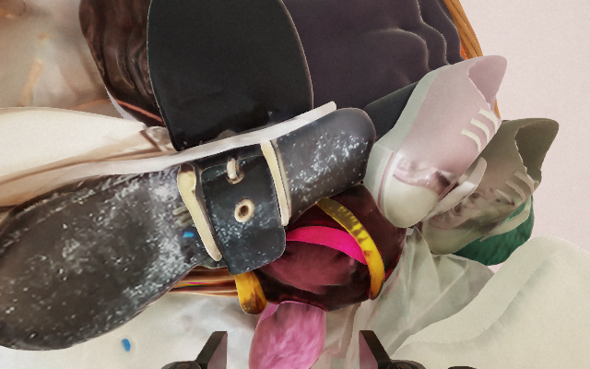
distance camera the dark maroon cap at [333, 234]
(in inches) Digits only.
7.0
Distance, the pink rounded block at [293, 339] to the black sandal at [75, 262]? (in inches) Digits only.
4.3
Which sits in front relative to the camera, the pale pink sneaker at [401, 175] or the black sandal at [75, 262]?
black sandal
